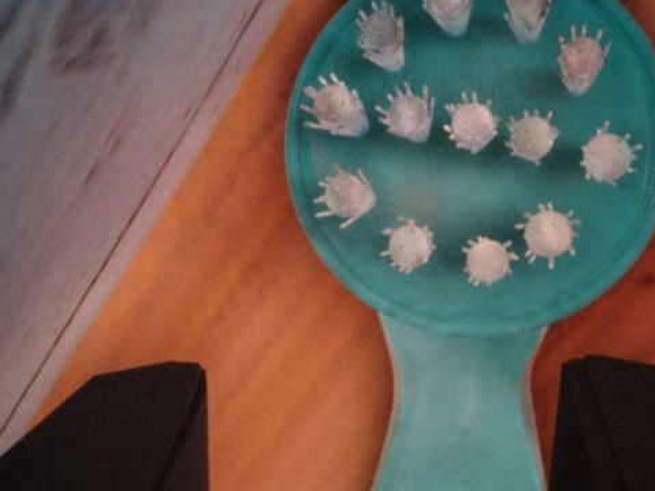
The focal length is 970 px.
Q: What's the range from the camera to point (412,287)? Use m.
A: 0.101 m
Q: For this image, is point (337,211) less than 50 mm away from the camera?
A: no
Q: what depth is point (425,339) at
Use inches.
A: 4.2 in
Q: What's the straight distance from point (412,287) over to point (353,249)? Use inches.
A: 0.3 in
